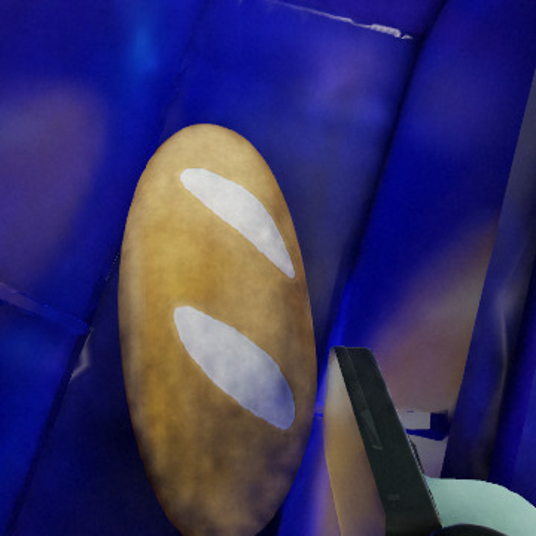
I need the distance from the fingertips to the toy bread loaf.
76 mm
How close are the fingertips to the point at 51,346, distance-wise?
107 mm
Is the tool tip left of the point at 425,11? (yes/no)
Yes
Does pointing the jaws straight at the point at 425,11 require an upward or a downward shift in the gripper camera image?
Up
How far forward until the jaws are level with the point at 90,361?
102 mm
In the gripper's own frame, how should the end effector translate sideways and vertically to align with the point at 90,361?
Left 32 mm, then down 67 mm
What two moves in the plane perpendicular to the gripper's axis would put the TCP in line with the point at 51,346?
Left 41 mm, then down 50 mm
